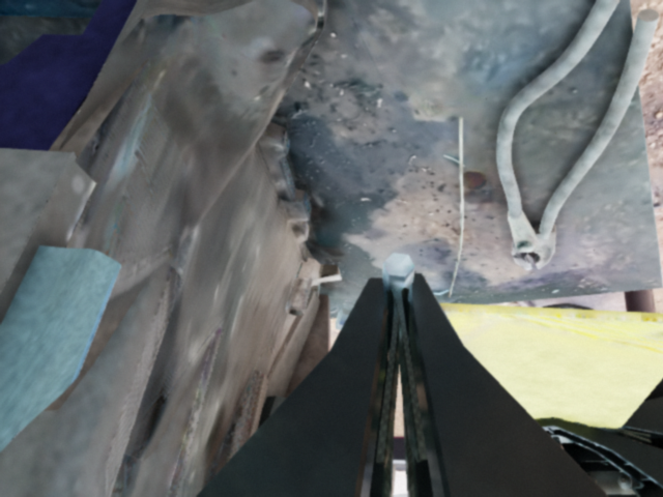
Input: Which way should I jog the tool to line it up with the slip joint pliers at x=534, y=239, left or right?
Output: Right
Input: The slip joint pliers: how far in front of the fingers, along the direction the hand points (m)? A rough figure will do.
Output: 0.23 meters
